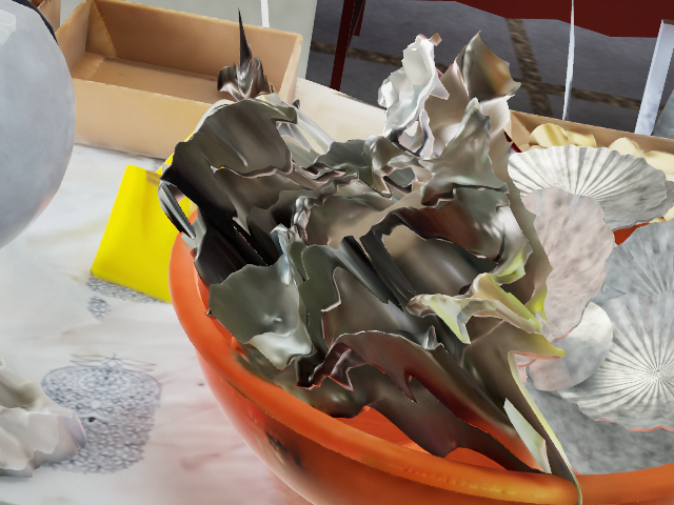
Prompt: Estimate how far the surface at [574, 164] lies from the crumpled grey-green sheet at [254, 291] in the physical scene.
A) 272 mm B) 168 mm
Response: A)

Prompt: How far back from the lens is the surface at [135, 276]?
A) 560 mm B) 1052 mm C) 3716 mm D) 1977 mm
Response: B)

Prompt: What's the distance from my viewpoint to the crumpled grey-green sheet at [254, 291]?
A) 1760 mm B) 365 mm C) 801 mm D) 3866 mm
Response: C)

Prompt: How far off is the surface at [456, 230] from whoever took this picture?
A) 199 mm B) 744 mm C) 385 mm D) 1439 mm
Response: B)

